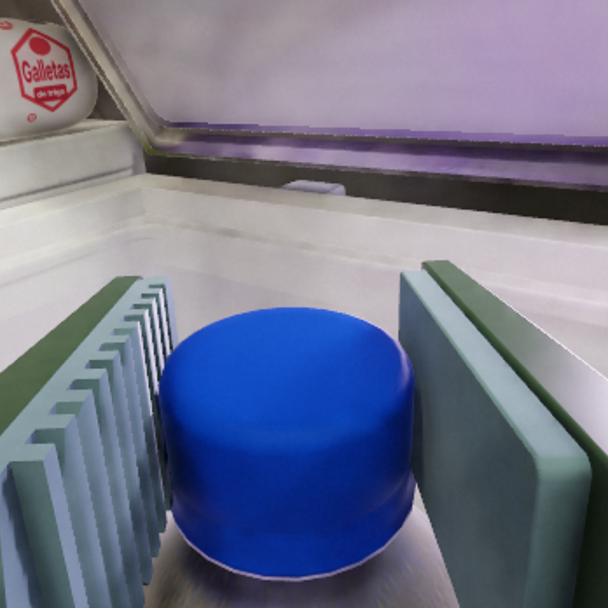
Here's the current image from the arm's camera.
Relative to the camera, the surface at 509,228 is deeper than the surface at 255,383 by 0.304 meters.
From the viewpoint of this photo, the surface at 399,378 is 0.066 meters away.
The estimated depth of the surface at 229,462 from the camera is 0.059 meters.
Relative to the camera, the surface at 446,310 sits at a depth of 0.062 meters.
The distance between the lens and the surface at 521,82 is 0.325 meters.
